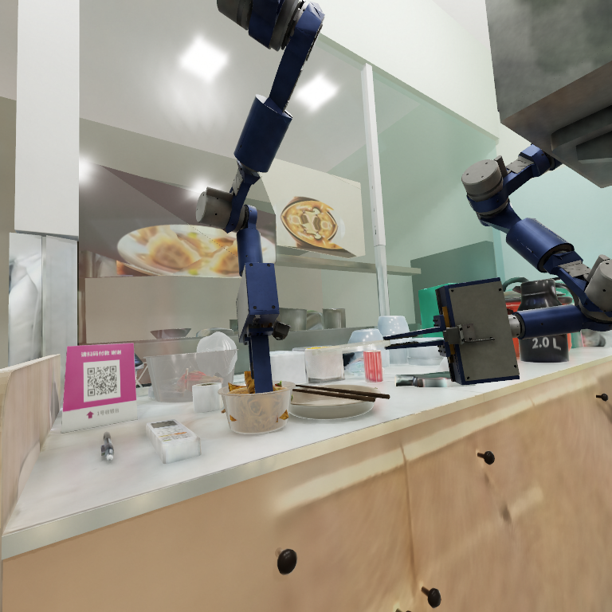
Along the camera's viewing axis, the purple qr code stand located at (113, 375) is 62.2 centimetres out.
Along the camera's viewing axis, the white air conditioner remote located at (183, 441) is 39.5 centimetres out.
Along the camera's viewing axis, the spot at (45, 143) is 78.9 centimetres out.
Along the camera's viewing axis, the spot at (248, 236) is 55.8 centimetres out.
